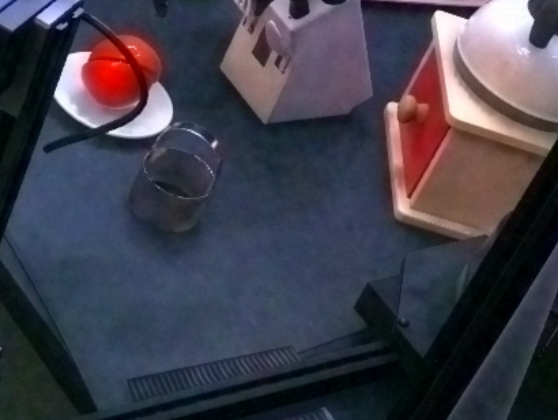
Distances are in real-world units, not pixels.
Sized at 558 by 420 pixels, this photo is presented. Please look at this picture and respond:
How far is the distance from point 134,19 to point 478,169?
12.46 inches

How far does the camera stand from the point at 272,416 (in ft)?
3.953

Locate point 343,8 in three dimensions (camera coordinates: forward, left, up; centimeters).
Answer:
(139.0, -5.0, 15.5)

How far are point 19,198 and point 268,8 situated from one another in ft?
0.850

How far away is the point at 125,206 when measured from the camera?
130.7 centimetres

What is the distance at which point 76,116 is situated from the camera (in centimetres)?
134.3

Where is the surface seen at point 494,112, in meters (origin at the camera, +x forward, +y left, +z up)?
(1.385, -0.166, 0.075)

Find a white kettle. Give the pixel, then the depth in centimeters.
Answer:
[493, 47], 137.6 centimeters

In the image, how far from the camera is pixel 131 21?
148.7 cm

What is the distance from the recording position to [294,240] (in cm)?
135.3

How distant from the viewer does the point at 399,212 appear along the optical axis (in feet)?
4.645

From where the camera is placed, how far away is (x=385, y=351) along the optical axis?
1.275m

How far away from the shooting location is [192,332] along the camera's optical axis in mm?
1234

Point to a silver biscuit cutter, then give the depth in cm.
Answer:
[181, 169], 133.6 cm
